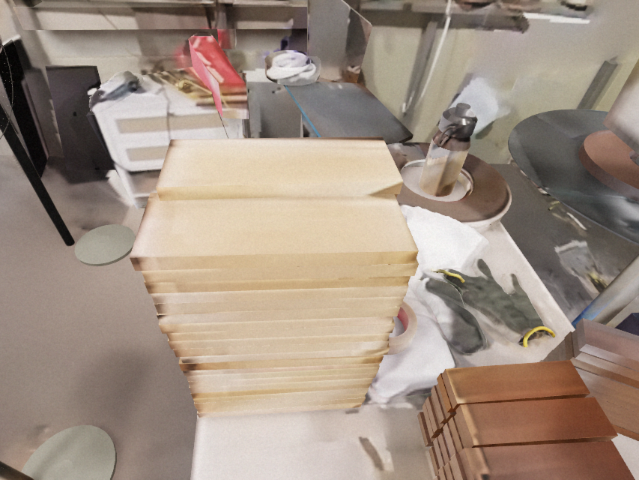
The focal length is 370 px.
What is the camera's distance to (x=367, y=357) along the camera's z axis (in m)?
0.471

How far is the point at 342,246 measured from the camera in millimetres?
339

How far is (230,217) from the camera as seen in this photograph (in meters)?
0.356

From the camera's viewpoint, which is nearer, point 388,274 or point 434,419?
point 388,274

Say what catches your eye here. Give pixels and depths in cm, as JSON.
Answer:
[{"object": "open grey glove", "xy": [481, 289], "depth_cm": 77.2}, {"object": "pale board", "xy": [185, 343], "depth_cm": 41.7}, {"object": "brown board", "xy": [592, 333], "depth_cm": 52.0}]

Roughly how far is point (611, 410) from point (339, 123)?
1.172 meters

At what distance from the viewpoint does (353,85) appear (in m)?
1.705

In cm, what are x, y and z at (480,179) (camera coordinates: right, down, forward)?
(44.3, -16.8, 103.9)

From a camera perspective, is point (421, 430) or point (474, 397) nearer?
point (474, 397)

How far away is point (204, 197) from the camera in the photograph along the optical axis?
37.2 cm

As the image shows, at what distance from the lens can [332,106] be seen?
1.537 metres

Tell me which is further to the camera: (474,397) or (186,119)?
(186,119)

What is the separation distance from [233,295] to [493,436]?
0.340 metres

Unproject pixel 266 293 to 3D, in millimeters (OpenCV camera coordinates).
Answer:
(-54, 53, 367)

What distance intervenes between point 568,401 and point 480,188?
25.47 inches

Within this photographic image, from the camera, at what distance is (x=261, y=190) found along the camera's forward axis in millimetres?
375

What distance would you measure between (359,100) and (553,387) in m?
1.368

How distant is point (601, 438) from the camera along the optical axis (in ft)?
1.470
